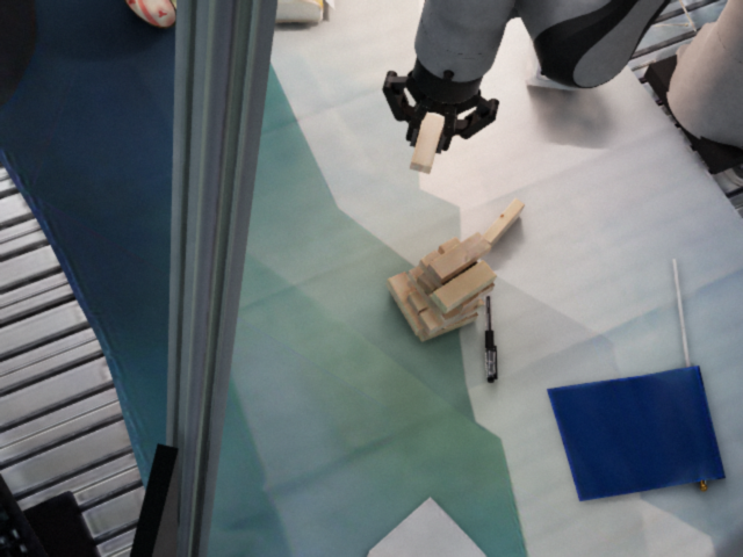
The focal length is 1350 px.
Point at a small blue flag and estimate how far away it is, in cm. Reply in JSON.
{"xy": [642, 440], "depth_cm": 156.4}
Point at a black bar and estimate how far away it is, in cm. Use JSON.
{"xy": [152, 513], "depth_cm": 87.1}
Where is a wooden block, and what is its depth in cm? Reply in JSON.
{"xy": [514, 212], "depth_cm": 166.2}
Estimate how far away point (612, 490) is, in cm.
153.0
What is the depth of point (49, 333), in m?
1.528
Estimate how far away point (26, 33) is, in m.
1.719
